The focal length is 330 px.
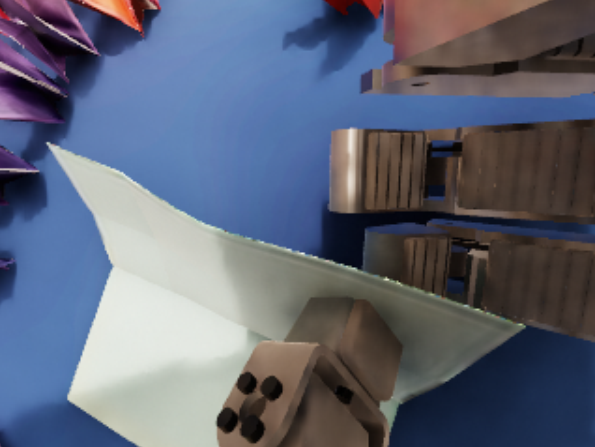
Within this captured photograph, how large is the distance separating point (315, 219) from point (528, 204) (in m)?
0.08

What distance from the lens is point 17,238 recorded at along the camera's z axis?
16.1 centimetres

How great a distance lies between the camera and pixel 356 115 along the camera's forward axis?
0.484 ft

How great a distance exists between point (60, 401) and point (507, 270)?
193 millimetres

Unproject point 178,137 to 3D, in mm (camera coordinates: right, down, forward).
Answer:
(-60, -43, 157)

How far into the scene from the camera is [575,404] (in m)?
0.13

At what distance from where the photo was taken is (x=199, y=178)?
0.15 metres

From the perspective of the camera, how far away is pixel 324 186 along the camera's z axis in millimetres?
145

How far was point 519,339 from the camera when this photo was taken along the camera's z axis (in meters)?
0.13

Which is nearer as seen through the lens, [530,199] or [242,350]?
[530,199]

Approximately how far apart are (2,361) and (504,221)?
241 millimetres

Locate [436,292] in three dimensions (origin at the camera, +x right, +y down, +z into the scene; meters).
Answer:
(0.039, 0.020, 0.097)

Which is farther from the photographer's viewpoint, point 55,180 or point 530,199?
point 55,180

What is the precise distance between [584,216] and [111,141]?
0.19m

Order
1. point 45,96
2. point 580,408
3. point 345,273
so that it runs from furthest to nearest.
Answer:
1. point 45,96
2. point 580,408
3. point 345,273

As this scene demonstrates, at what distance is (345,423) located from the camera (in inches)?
2.66

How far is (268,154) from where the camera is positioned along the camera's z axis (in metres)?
0.15

